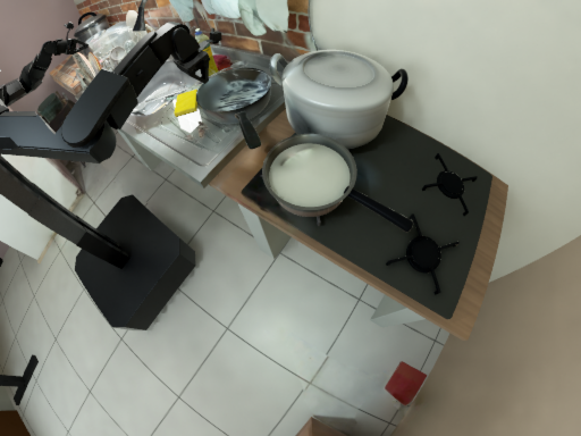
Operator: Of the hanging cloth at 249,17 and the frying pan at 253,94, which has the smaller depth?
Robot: Pretty sure it's the hanging cloth.
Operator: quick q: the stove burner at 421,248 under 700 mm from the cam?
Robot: yes
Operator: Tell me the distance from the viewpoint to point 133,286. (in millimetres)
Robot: Close to 1105 mm.
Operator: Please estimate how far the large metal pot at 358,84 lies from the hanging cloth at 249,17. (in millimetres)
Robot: Estimated: 423 mm.
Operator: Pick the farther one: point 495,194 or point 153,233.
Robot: I'd go with point 153,233.
